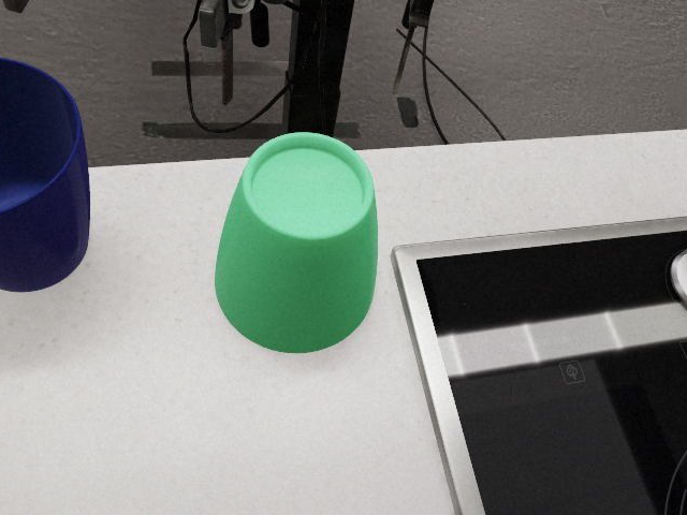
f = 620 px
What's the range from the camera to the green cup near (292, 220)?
The green cup near (292, 220) sits about 23.6 cm away.
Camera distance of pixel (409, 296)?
Looks like 30.2 cm.
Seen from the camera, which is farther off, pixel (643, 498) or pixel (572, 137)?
Pixel (572, 137) sits farther back.
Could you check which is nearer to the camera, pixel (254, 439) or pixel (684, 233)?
Pretty sure it's pixel (254, 439).
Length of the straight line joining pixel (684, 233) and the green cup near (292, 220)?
Approximately 23.7 cm.
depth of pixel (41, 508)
Depth: 24.3 cm.
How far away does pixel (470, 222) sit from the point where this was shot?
33.7 cm from the camera.
